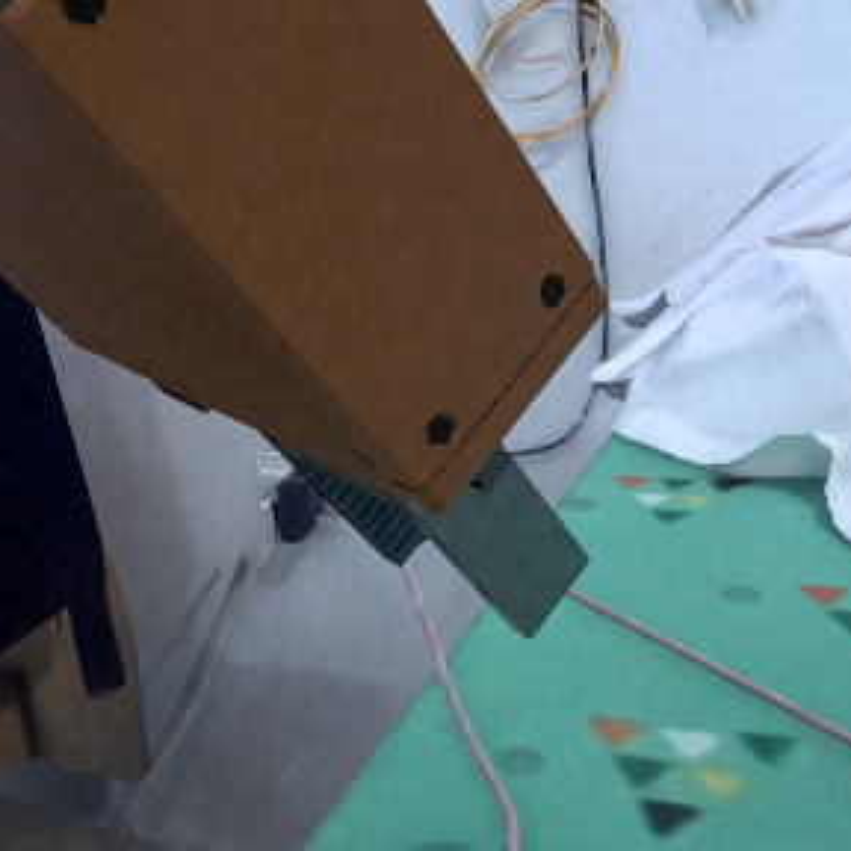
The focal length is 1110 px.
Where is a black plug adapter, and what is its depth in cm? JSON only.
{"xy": [299, 527], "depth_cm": 127.3}
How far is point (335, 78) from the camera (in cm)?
13.4
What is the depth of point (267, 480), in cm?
132.1
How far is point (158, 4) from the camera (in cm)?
12.1
